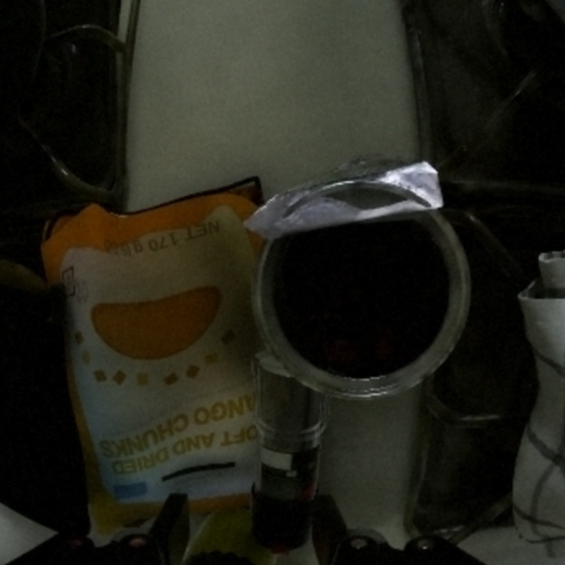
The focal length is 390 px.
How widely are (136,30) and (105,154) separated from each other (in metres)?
0.089

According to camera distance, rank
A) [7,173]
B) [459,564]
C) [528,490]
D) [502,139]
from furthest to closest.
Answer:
[7,173] > [502,139] > [528,490] > [459,564]

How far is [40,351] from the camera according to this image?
17.4 centimetres

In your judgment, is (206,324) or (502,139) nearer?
(206,324)

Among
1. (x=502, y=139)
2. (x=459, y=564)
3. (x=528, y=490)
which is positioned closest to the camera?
(x=459, y=564)

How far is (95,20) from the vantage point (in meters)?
0.229

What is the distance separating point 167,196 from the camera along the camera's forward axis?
220 millimetres

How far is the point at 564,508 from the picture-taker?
4.33 inches

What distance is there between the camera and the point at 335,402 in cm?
22.1

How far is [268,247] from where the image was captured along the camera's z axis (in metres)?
0.149

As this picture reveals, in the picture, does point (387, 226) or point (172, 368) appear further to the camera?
point (172, 368)

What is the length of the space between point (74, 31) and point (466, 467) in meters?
0.382

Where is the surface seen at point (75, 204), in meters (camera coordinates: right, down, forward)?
(-0.132, -0.050, 0.223)

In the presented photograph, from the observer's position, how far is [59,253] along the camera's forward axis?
0.157m

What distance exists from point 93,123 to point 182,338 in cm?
17.5

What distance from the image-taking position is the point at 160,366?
0.181 metres

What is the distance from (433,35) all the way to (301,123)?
10.7 centimetres

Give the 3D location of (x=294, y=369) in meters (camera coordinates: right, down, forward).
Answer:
(0.005, 0.035, 0.153)

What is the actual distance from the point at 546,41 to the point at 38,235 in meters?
0.354

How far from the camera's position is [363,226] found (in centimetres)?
17.1

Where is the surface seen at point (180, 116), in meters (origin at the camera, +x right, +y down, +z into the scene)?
(-0.060, -0.099, 0.213)

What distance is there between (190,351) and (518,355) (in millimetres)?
199

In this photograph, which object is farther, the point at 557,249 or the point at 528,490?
the point at 557,249
